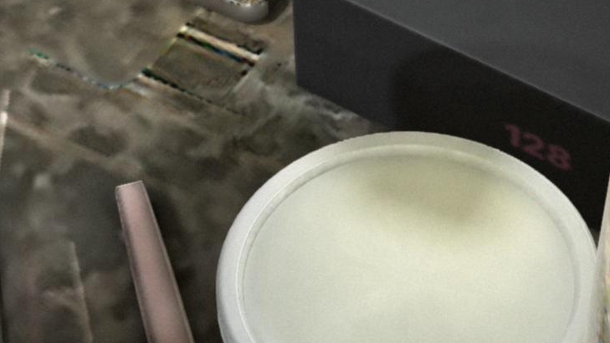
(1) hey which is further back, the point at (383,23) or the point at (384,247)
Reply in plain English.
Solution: Of the two, the point at (383,23) and the point at (384,247), the farther is the point at (383,23).
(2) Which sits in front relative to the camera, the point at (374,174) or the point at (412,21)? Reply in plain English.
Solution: Weighing the point at (374,174) against the point at (412,21) for camera distance, the nearer is the point at (374,174).
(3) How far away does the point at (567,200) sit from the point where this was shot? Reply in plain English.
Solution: The depth of the point at (567,200) is 658 mm.
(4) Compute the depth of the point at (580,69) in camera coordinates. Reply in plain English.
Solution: Seen from the camera, the point at (580,69) lies at a depth of 765 mm.
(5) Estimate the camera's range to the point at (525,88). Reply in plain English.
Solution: The point at (525,88) appears at a camera distance of 764 mm.
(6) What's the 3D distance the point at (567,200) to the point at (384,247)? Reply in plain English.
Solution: The distance separating the point at (567,200) and the point at (384,247) is roughly 51 mm.
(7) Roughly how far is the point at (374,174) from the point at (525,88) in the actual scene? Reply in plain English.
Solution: As the crow flies, the point at (374,174) to the point at (525,88) is 111 mm.
